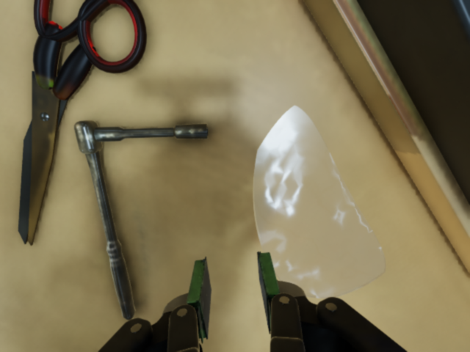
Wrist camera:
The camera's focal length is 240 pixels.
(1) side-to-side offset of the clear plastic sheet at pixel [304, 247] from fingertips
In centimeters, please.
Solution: right by 7.0 cm
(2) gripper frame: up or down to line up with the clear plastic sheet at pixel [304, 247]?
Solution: down
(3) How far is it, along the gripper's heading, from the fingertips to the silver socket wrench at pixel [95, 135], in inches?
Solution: about 2.6 in
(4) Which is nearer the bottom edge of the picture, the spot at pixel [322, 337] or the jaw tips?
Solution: the spot at pixel [322, 337]
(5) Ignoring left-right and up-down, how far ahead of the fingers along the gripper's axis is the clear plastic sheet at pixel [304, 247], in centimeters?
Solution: about 7.0 cm
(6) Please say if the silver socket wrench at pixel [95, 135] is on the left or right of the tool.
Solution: left
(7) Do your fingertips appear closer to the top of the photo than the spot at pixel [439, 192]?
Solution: no
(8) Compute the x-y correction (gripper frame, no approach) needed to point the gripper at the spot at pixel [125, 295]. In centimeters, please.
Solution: left by 10.7 cm, then down by 8.0 cm
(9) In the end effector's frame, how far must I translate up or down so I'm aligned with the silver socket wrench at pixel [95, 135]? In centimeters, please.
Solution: up by 8.0 cm
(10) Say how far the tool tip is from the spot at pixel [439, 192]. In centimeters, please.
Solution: about 18.3 cm
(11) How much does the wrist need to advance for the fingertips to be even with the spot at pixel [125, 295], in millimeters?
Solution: about 74 mm
